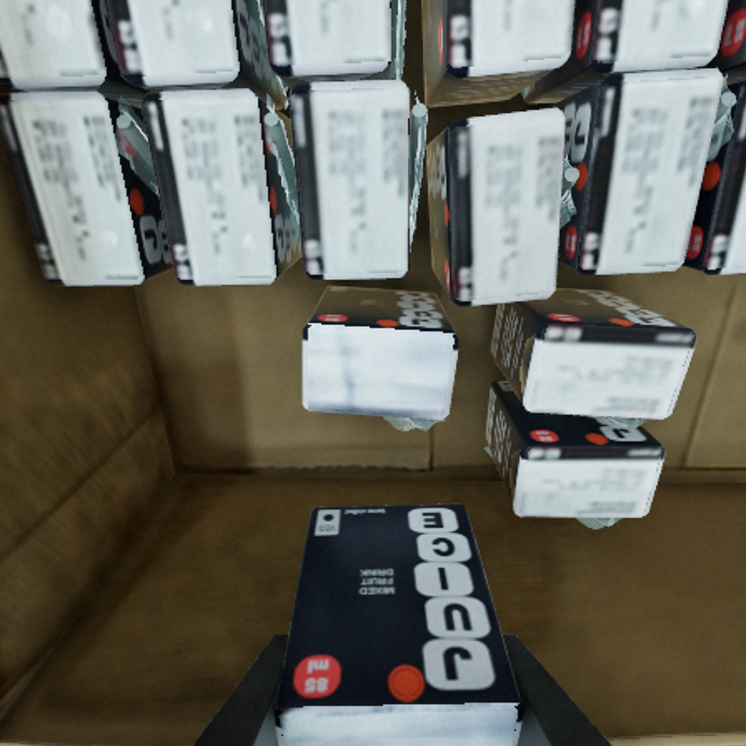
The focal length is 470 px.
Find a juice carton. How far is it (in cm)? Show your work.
Position in the image: (403, 613)
Opposite edges: (285, 651), (507, 651)
Span in pixels = 507 - 285 = 222 px
Actual span ~ 4.7 cm
Distance from the camera = focal length * actual span / span in pixels = 470 * 4.7 / 222 = 10.0 cm
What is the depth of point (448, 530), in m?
0.132
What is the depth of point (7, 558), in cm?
13.1
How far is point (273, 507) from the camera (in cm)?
21.9
